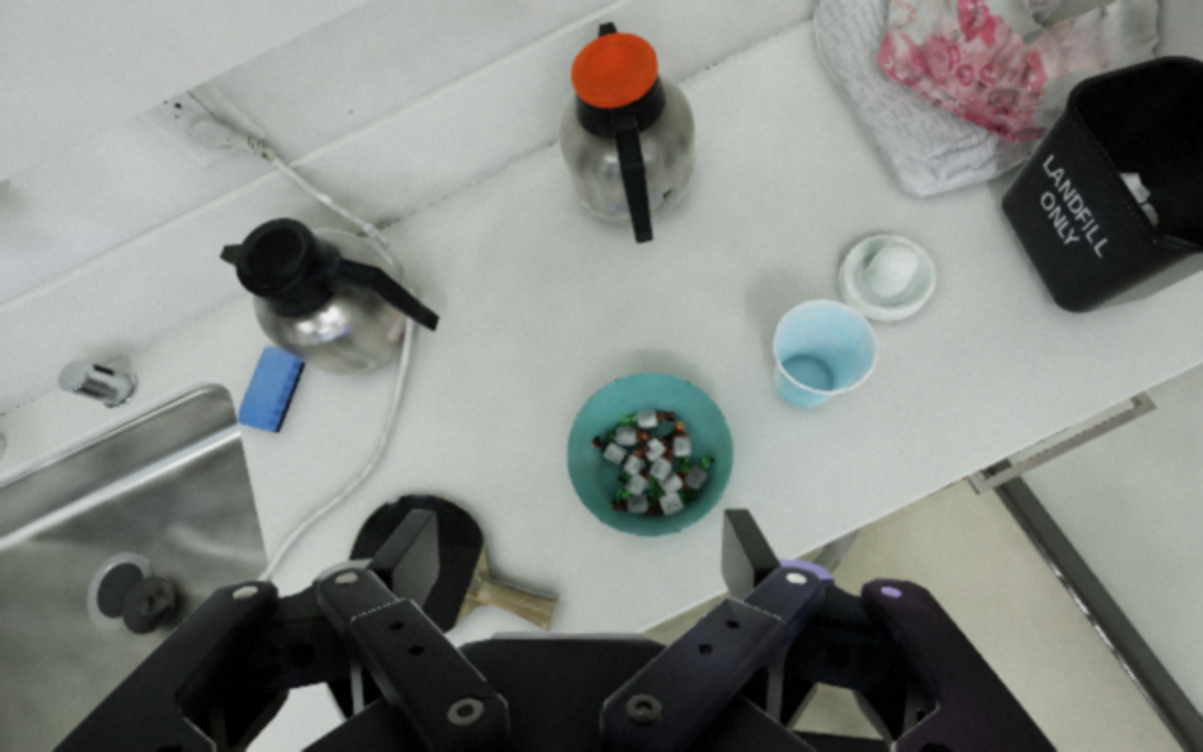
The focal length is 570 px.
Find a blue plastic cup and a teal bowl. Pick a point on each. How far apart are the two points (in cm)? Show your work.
Blue plastic cup: pixel (824, 358), depth ~ 64.2 cm
Teal bowl: pixel (705, 423), depth ~ 63.0 cm
Gap in the image plane ~ 15.3 cm
Depth gap = 64.2 - 63.0 = 1.2 cm
Straight-line distance = sqrt(gap in the image plane**2 + depth gap**2) = sqrt(15.3**2 + 1.2**2) = 15.3 cm
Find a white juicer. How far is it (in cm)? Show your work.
Location: (874, 282)
Edge pixels: (846, 257), (928, 298)
Span in pixels = sqrt((928 - 846)**2 + (298 - 257)**2) = 92 px
Physical span ~ 9.8 cm
Depth = focal length * physical span / span in pixels = 570 * 9.8 / 92 = 60.7 cm
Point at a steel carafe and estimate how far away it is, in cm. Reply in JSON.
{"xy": [339, 296], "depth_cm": 63.4}
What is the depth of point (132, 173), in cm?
61.0
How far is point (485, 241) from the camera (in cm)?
77.5
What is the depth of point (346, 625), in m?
0.110
